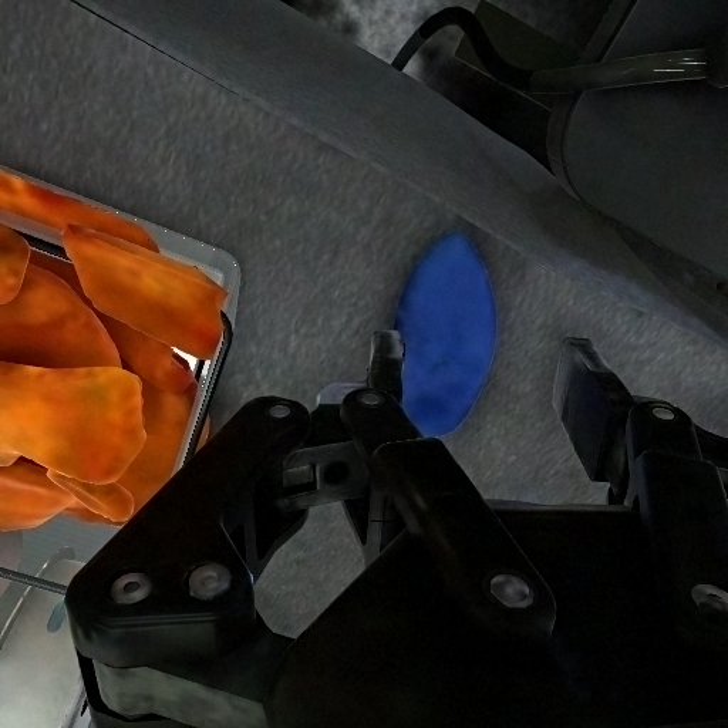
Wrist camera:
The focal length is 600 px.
Of the two, the point at <117, 189> and the point at <693, 272>, the farther is the point at <693, 272>.
Of the point at <337, 514> and the point at <519, 105>, the one sitting further away is the point at <519, 105>.
The estimated depth of the point at <60, 88> from the camera is 160 millimeters.
The image puts the point at <531, 194> at a depth of 223 millimeters.
The point at <521, 246> lies at roughly 177 millimeters from the camera.
Between the point at <519, 105> and the point at <117, 189>, the distance is 780 millimeters.
